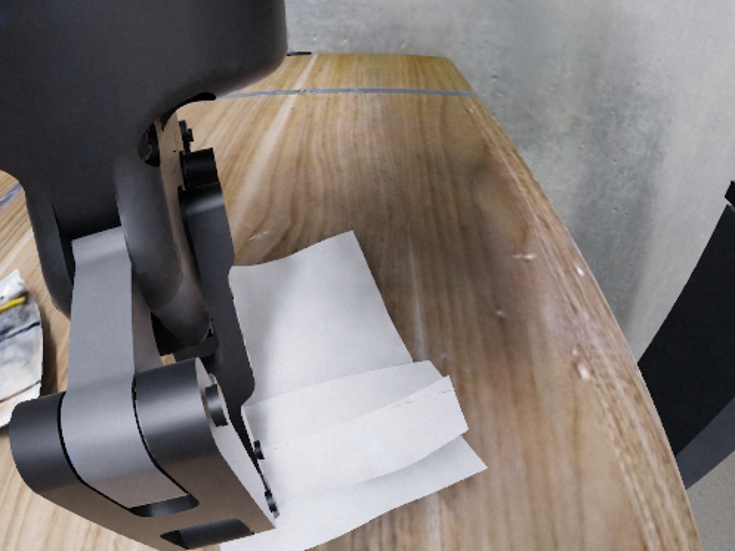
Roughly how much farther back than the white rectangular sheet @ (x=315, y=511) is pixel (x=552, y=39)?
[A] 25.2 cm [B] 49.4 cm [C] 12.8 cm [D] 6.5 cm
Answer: [B]
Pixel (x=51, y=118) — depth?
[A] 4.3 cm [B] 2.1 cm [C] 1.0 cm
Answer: [A]
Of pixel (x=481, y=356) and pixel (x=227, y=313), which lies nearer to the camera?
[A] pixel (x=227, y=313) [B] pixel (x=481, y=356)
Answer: [A]
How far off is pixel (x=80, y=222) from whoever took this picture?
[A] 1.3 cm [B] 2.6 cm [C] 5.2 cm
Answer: [C]
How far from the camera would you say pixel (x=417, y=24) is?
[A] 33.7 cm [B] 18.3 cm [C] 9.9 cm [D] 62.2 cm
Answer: [D]
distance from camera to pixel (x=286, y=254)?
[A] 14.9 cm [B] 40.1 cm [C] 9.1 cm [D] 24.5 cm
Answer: [D]
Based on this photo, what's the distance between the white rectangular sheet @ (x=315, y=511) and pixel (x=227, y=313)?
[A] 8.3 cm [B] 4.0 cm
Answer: [A]
